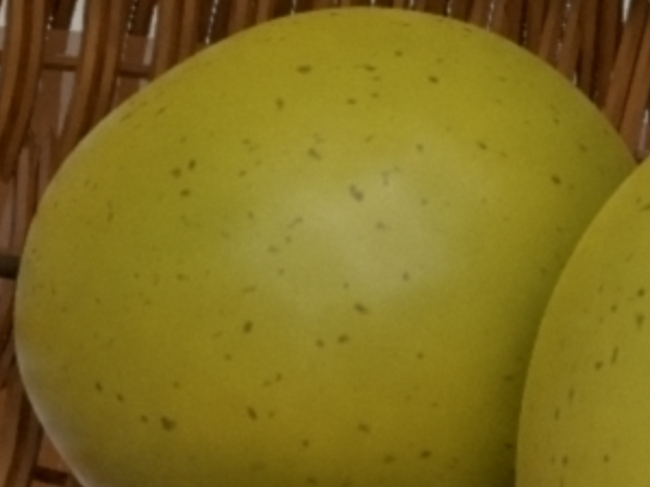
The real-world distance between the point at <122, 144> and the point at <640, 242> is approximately 6.1 cm.
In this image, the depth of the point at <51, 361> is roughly 47.4 cm.
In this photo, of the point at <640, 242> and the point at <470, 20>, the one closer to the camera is the point at <640, 242>.
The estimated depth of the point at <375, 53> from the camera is 46.8 cm.
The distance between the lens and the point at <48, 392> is 47.6 cm.
